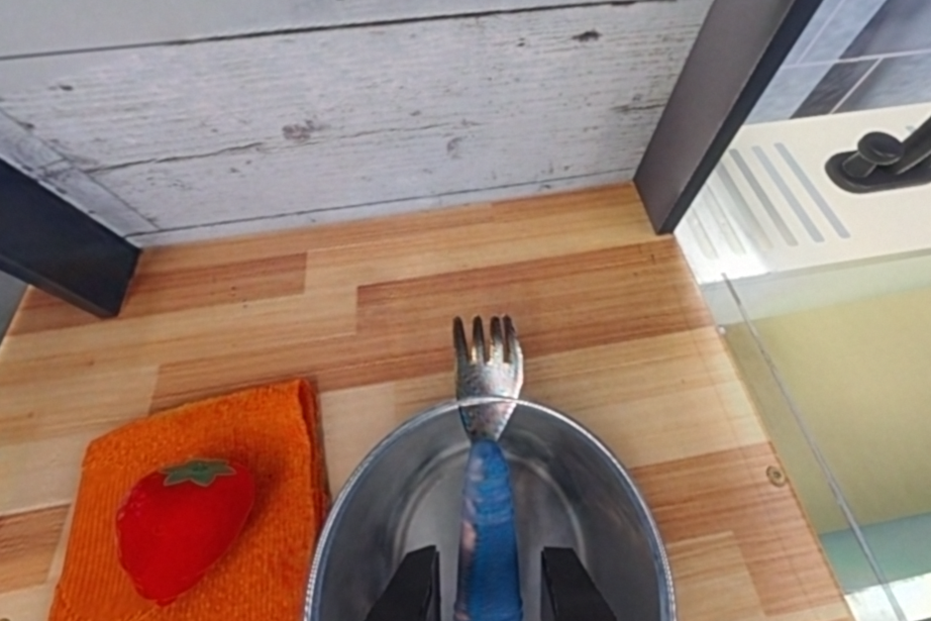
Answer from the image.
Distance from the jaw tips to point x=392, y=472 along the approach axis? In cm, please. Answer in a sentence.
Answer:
To be level with point x=392, y=472, the gripper must still advance 2.8cm.
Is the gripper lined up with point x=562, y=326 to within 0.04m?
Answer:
No
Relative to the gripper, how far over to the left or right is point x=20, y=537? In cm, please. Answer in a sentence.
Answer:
With respect to the gripper tips, the lateral displacement of point x=20, y=537 is 20.6cm left.
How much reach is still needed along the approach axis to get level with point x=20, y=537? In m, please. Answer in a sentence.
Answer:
The remaining forward travel before the fingers are even with point x=20, y=537 is 0.037m.
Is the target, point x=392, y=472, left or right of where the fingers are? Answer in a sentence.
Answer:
Measured against the claw, point x=392, y=472 lies left.
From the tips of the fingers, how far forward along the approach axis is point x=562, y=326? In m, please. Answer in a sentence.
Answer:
The axial distance from the jaws to point x=562, y=326 is 0.079m.
